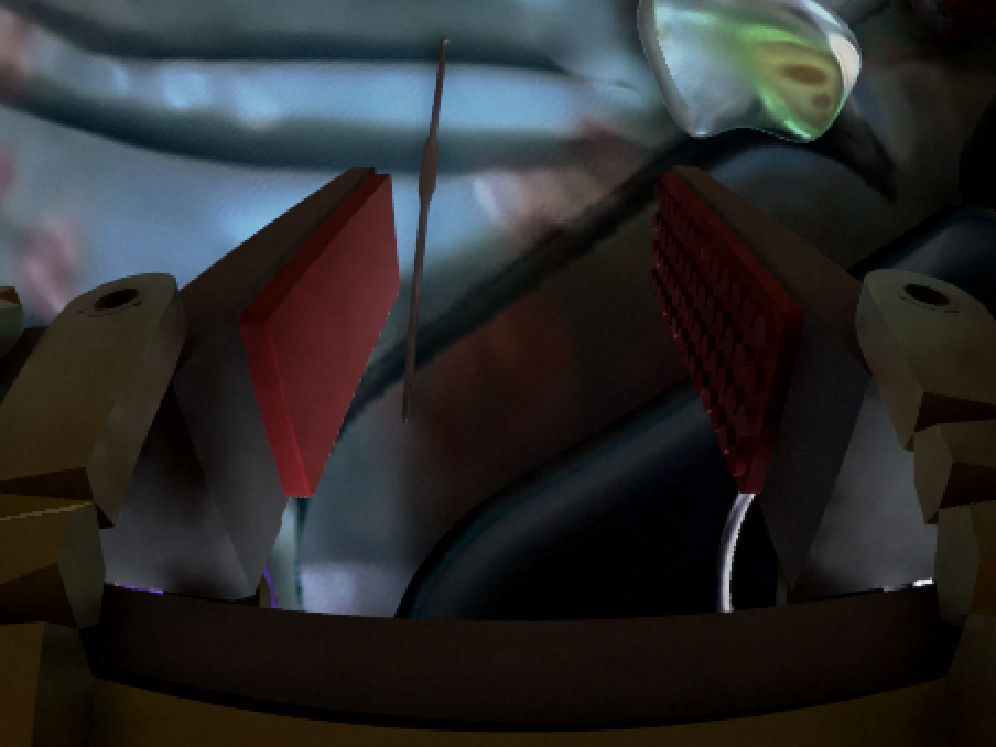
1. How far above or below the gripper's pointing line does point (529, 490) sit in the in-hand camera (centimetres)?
6.4 centimetres down.
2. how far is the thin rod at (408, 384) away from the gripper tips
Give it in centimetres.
9.2 centimetres.
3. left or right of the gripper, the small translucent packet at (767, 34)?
Right.
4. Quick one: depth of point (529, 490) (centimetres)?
14.1 centimetres.
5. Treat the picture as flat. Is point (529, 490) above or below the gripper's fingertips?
Below.
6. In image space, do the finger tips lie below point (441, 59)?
Yes.
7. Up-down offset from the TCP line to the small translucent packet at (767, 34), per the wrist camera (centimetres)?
3.9 centimetres up.
